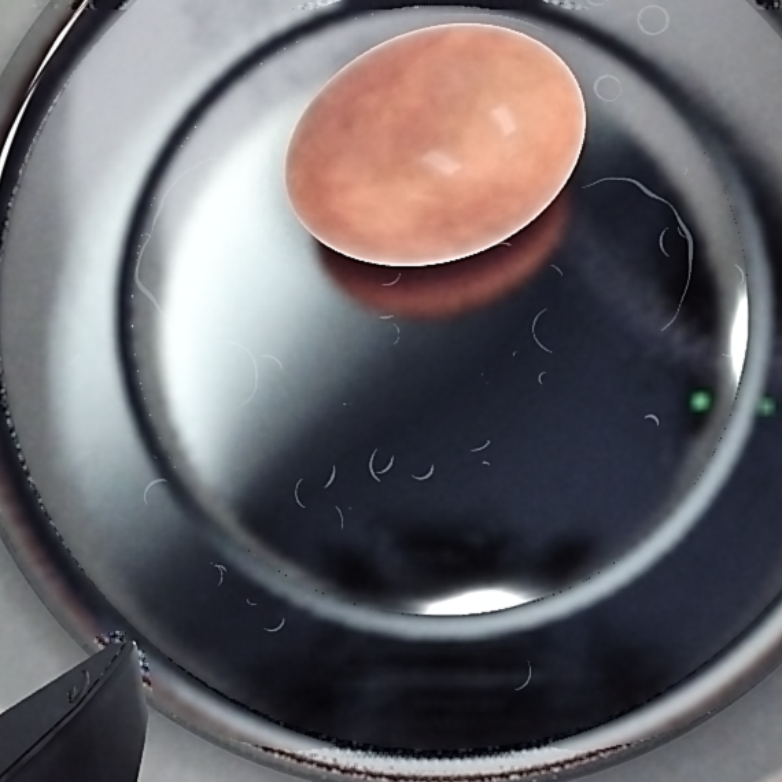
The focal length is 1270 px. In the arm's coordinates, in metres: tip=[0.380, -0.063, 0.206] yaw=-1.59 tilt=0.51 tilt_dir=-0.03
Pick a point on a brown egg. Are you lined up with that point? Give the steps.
Brown egg: at (475, 161)
Going straight down, the gripper lands at: (475, 643)
Error right in the image ≈ 0.002 m
Error up in the image ≈ 0.085 m
Image right, in the arm's axes = (cos(yaw), sin(yaw)) = (cos(-1.59), sin(-1.59)) = (-0.019, -1.000)
Image up, in the arm's axes = (-sin(yaw), cos(yaw)) = (1.000, -0.019)
Move = error right · image right + error up · image up = 0.002 · (-0.019, -1.000) + 0.085 · (1.000, -0.019) = (0.085, -0.004) m
Goal = tip + move = (0.380, -0.063) + (0.085, -0.004) = (0.465, -0.067) m
Distance to move = √(0.085² + (-0.004)²) = 0.085 m
Lined up (within 0.02 m)? 0.085 ≥ 0.02, so no
